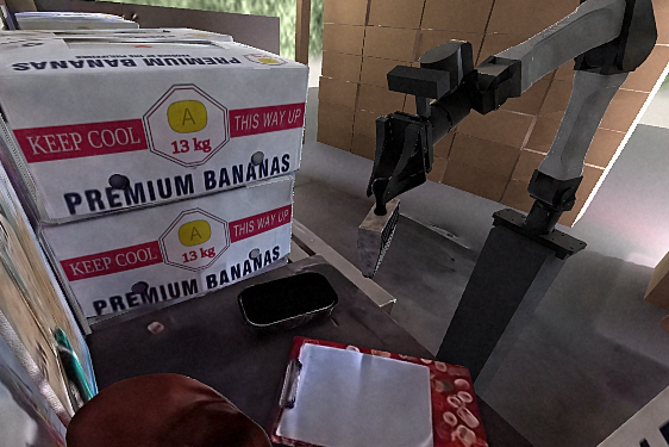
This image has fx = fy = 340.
- Please tell me whether the reddish-brown pouch near column 144, row 439 or the banana carton near column 214, row 101 is farther from the camera.
- the banana carton
- How long does the banana carton near column 214, row 101 measure from end to end? Use inches. Roughly is fine.
- 20 inches
- Estimate how far from the lens the stamp near column 375, row 246 is. Use inches. Roughly is fine.
- 23 inches
